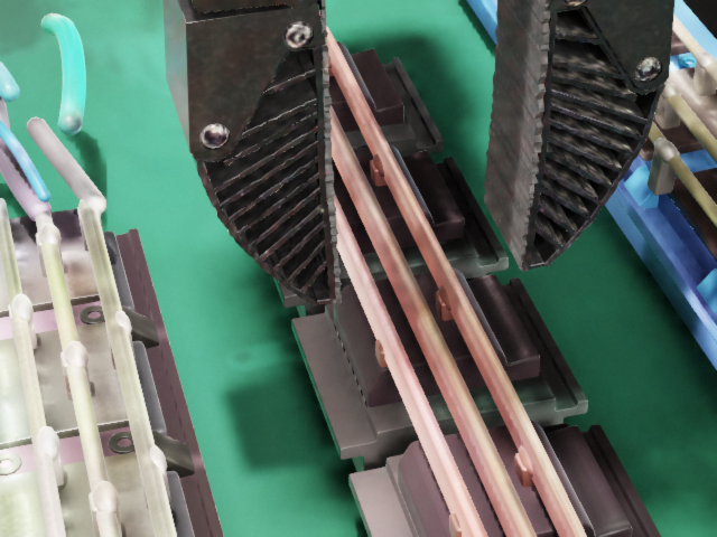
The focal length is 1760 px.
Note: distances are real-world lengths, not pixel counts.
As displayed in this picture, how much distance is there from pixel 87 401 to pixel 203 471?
0.03 meters

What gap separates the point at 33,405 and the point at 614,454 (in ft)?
0.39

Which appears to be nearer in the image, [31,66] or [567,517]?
[567,517]

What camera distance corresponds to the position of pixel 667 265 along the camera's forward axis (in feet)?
1.34

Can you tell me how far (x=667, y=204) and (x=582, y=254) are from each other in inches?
1.14

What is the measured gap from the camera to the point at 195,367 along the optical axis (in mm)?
408

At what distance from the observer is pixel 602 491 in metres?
0.34

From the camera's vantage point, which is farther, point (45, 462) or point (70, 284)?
point (70, 284)

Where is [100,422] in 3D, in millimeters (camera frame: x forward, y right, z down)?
(355, -52, 31)

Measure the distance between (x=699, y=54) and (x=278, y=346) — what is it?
13.1cm

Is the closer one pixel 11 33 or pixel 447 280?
pixel 447 280

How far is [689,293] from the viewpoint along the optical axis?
15.76 inches

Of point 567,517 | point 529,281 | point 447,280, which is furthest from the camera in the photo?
point 529,281

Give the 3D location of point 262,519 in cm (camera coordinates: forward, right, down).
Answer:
(37.0, -2.0, 5.3)

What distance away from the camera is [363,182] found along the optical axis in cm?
40.4

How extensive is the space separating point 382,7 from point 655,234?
15.5 centimetres

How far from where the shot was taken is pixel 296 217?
0.34 metres

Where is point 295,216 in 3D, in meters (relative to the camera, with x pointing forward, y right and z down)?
(0.341, -0.012, -0.010)

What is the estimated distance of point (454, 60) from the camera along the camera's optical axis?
0.51m

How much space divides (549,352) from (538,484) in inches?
2.40

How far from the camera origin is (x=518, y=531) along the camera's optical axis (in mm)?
316

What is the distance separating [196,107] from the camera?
316 millimetres

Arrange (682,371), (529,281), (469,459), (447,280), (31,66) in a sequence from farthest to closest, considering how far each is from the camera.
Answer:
(31,66) > (529,281) > (682,371) > (447,280) > (469,459)
